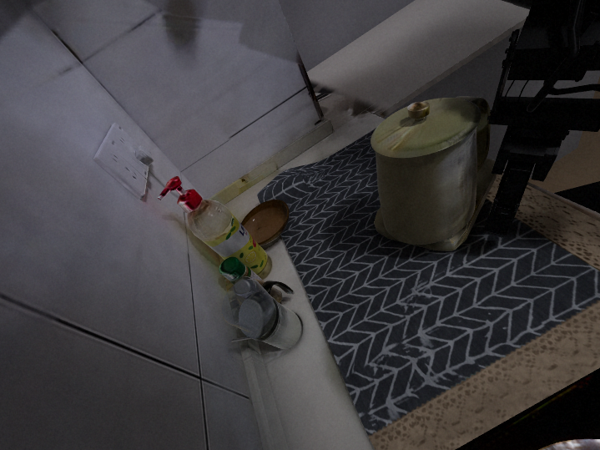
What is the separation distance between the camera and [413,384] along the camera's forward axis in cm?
36.0

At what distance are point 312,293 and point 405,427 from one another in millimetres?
234

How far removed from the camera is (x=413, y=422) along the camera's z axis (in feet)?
1.098

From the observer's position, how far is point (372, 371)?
389 mm

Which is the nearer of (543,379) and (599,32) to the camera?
(599,32)

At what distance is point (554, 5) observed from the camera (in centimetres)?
26.1

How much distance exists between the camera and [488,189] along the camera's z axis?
48.3 centimetres

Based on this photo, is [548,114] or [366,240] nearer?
[548,114]

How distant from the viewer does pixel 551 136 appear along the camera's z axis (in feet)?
1.016

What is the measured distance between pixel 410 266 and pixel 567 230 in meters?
0.216

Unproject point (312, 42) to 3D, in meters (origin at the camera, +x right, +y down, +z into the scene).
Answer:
(0.055, -0.833, 1.268)

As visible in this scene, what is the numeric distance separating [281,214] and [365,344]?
37.4 centimetres

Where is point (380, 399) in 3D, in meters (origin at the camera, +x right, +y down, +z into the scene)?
(0.106, 0.229, 0.363)

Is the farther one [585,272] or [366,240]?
[366,240]

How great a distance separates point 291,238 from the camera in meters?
0.627

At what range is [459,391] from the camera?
33.7 cm

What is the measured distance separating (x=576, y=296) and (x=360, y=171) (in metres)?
0.444
